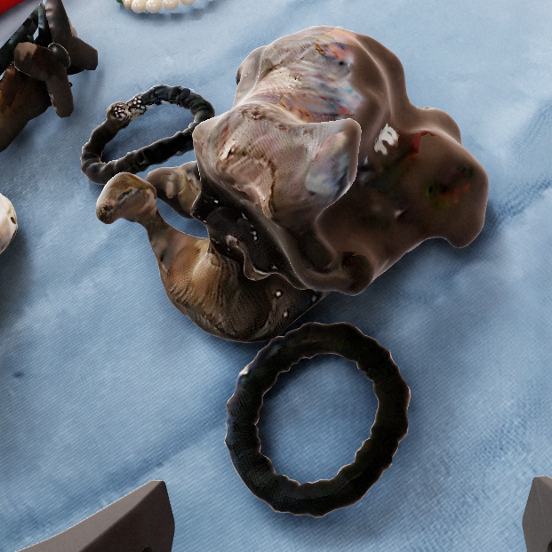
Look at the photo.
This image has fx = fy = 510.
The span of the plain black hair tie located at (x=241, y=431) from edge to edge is 5.2 centimeters.
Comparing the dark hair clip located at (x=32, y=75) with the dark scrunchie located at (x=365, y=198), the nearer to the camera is the dark scrunchie.
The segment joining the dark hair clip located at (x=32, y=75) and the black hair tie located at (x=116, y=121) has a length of 4.7 centimeters.
